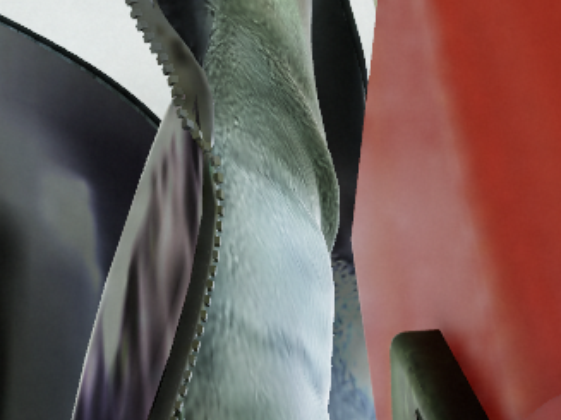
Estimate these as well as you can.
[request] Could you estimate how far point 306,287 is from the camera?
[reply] 396 millimetres
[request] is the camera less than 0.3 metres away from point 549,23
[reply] yes
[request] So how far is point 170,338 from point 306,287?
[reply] 75 millimetres
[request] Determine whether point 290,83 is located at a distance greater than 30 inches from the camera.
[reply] no
